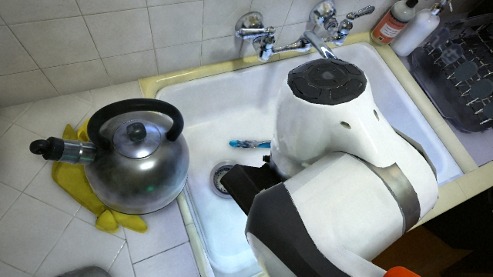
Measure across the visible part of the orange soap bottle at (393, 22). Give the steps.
Physical span ≈ 6.5 cm
Edge pixels: (385, 15), (401, 30)
Span in the image = √((401 − 385)² + (30 − 15)²) = 22 px
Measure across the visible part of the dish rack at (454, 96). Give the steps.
Physical span ≈ 30.2 cm
Edge pixels: (452, 20), (452, 122)
Span in the image = 122 − 20 = 102 px
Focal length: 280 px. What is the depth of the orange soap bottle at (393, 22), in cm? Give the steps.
Distance from the camera = focal length × physical span / span in the image = 280 × 6.5 / 22 = 82.7 cm
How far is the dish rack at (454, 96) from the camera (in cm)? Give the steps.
Distance from the camera = focal length × physical span / span in the image = 280 × 30.2 / 102 = 82.9 cm
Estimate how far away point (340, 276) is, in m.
0.17
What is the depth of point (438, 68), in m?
0.88
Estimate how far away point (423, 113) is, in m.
0.82
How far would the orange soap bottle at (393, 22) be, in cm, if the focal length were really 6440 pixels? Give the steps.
Distance from the camera = focal length × physical span / span in the image = 6440 × 6.5 / 22 = 1902.7 cm
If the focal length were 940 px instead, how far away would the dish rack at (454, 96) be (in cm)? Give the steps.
Distance from the camera = focal length × physical span / span in the image = 940 × 30.2 / 102 = 278.3 cm
